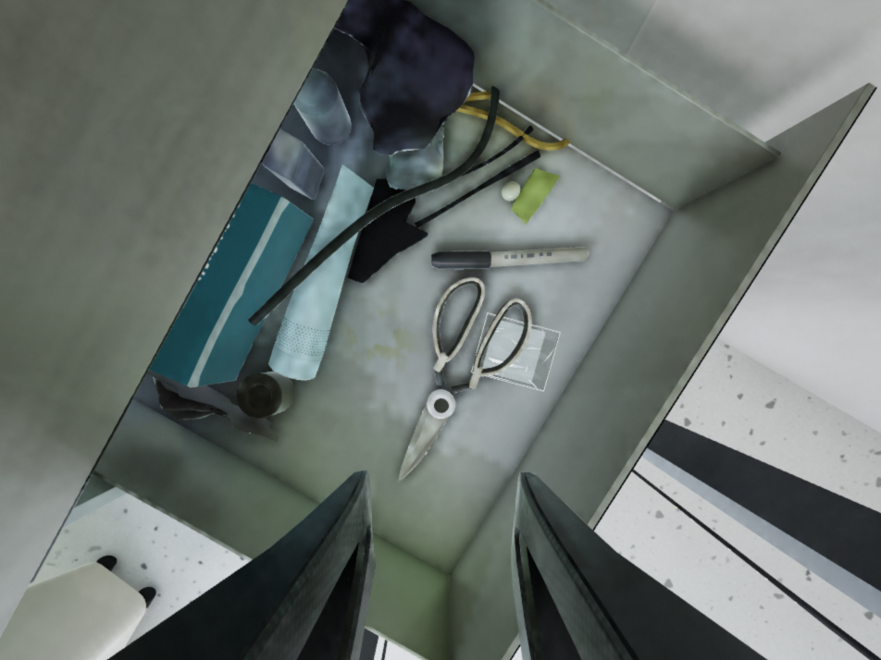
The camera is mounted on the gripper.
Input: Is pixel x=832, y=510 on the left or right of the gripper as seen in the photo?
Output: right
Input: What move do the gripper fingers need, in their own frame, to reach the dark pouch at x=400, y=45 in centimeters? Spell it out.
Output: three centimetres to the left, fifteen centimetres up, twenty-seven centimetres forward
Input: Which way should the end effector shift to line up with the black cable at x=386, y=204, left or right?
Output: left
